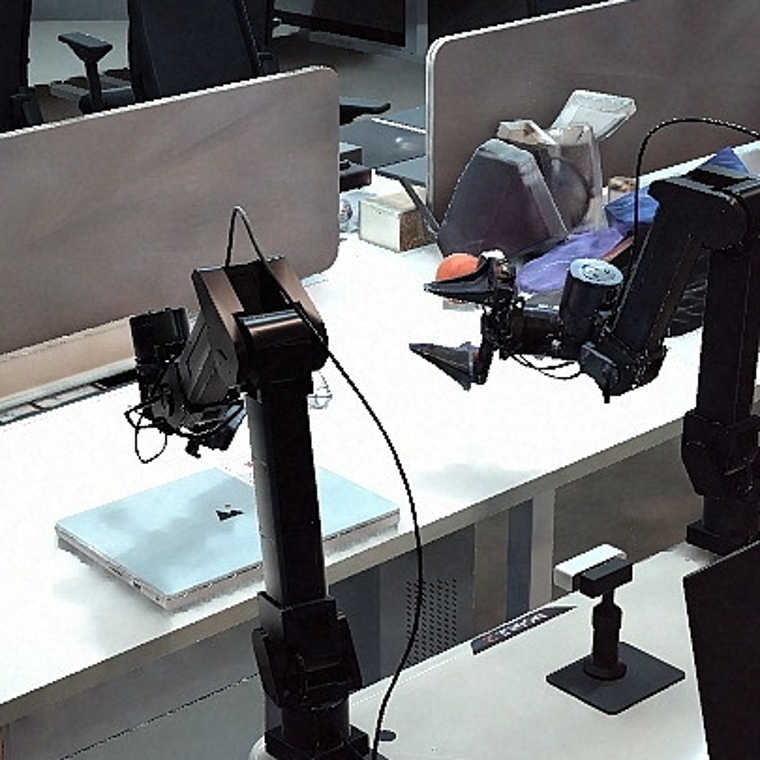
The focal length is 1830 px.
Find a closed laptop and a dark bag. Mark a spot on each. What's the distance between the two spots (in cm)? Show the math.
Closed laptop: at (196, 526), depth ≈ 202.9 cm
Dark bag: at (522, 201), depth ≈ 285.0 cm
Offset across the image ≈ 67.2 cm
Depth offset = 285.0 − 202.9 = 82.1 cm
Total distance = √(offset across the image² + depth offset²) = √(67.2² + 82.1²) = 106.1 cm
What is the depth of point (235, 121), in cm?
264.4
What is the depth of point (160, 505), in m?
2.083
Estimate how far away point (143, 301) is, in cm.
263.1
